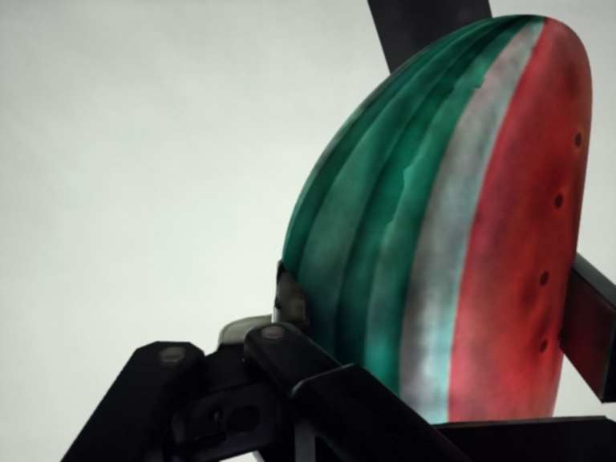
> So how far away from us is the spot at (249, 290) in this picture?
about 13.1 inches
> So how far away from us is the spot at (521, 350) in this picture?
about 5.8 inches
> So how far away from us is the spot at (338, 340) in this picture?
about 5.5 inches
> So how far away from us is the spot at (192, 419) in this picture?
about 4.5 inches
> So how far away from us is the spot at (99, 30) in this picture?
about 11.2 inches
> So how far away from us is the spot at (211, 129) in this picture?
about 11.9 inches
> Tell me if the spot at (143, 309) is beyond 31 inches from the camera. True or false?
false
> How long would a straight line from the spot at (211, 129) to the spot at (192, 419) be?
about 8.0 inches
